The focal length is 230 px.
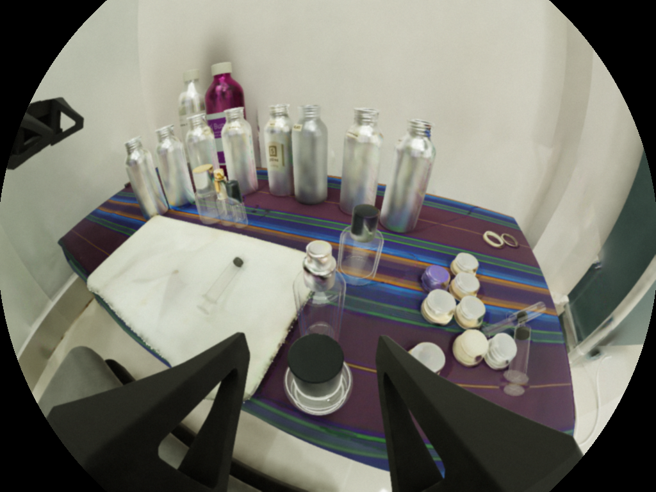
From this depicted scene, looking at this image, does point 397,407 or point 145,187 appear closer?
point 397,407

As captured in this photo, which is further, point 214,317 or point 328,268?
point 214,317

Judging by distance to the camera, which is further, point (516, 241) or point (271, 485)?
point (516, 241)

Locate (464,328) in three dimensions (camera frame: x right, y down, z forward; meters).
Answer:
(0.131, 0.079, 0.182)

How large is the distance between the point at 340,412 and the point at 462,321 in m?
0.14

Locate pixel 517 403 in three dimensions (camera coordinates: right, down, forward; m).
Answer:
(0.165, 0.137, 0.114)

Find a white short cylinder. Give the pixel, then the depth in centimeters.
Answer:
(470, 307), 18.2 centimeters

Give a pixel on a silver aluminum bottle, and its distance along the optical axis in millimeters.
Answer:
(305, 134), 282 millimeters

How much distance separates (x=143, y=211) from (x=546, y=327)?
2.055ft

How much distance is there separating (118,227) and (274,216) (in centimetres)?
34.2

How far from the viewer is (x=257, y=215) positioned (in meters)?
0.33

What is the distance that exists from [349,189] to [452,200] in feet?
0.72

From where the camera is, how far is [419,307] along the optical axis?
0.20m

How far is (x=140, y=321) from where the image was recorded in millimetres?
169

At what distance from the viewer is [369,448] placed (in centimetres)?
11.1

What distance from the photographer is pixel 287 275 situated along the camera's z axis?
0.23 metres

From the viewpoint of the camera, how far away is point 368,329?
0.19 meters

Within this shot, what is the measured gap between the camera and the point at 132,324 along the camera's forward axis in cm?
16.5

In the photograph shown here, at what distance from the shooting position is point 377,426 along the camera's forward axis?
4.87 inches
